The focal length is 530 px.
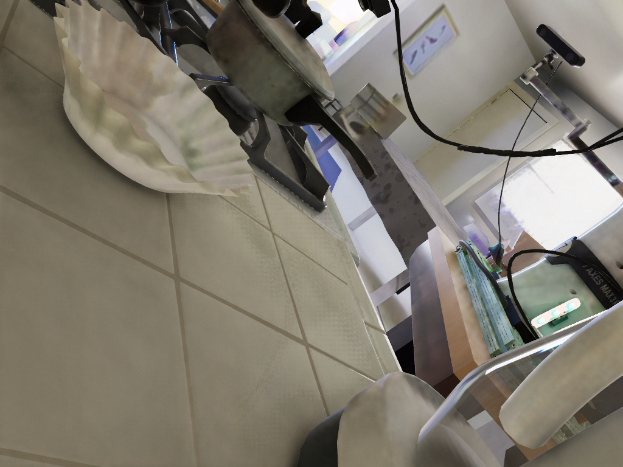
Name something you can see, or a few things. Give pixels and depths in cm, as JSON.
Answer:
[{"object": "pot", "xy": [282, 92], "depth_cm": 55.4}, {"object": "stove grate", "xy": [297, 137], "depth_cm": 68.4}, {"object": "coffee filter", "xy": [148, 116], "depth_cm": 37.5}]

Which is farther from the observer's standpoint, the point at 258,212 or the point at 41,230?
the point at 258,212

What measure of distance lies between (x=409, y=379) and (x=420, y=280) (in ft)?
2.268

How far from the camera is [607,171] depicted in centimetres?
138.2

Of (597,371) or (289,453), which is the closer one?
(597,371)

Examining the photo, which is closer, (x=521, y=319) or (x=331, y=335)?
(x=331, y=335)

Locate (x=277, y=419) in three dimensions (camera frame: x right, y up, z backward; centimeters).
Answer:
(-1.7, -9.6, -27.4)

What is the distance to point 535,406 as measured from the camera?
0.174m

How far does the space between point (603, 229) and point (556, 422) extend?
0.733m

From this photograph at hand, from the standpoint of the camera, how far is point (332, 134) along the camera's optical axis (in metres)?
0.562

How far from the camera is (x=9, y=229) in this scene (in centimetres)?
21.1

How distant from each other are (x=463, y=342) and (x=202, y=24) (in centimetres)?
49.2

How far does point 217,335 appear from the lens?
0.916 ft

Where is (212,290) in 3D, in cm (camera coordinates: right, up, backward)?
(-5.6, -3.2, -30.3)

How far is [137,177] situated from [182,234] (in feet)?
0.137

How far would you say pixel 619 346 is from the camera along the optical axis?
16.0 centimetres

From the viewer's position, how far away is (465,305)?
785mm

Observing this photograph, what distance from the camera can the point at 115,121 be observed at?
0.264 m
